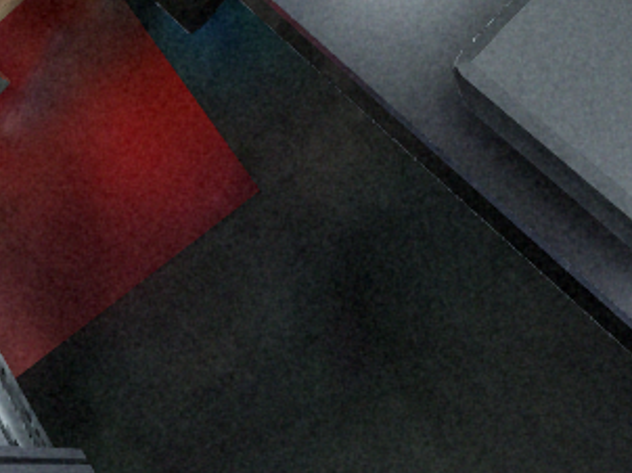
Input: Between point (x=287, y=201) and point (x=300, y=17), what's closest to the camera?
1: point (x=287, y=201)
2: point (x=300, y=17)
Output: 2
Input: camera to point (x=630, y=304) distance pls
1: 2.8 ft
2: 1.3 ft
3: 0.6 ft
Output: 2
Input: Looking at this photo, what's the depth of point (x=19, y=149)?
1: 14.8 ft
2: 8.1 ft
3: 4.5 ft
4: 27.0 ft
Output: 3
